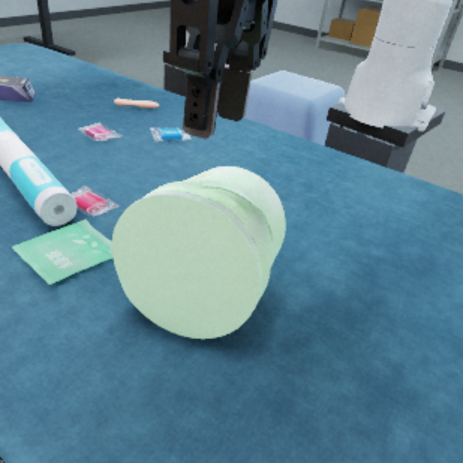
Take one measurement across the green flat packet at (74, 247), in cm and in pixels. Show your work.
True size: about 9.0 cm
Endpoints: (31, 265), (103, 236)
Size in the image = sqrt((103 - 31)^2 + (265 - 236)^2) = 78 px
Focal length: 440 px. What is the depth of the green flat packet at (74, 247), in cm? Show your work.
Depth = focal length * true size / size in the image = 440 * 9.0 / 78 = 50.8 cm
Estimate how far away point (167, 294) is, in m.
0.397
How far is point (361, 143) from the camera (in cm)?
87.3
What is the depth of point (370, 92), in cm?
83.0
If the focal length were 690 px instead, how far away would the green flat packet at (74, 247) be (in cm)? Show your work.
Depth = focal length * true size / size in the image = 690 * 9.0 / 78 = 79.6 cm
